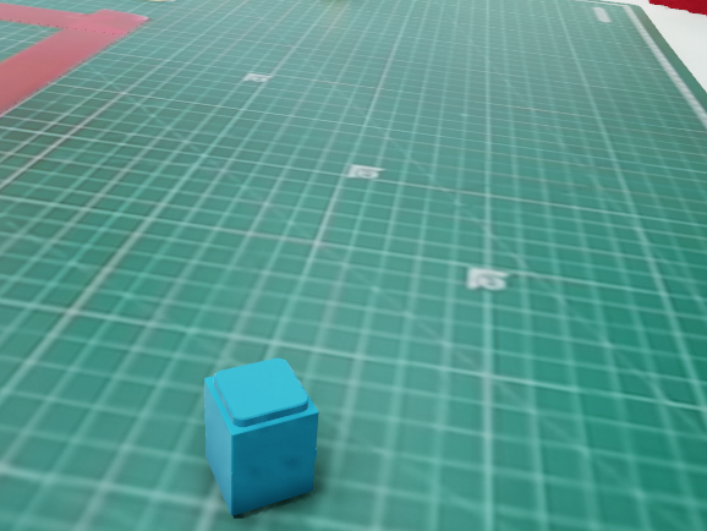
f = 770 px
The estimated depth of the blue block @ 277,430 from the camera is 0.131 metres.
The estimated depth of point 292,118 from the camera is 0.312 metres.
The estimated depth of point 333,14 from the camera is 0.470 metres.
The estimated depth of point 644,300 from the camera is 0.213 metres.
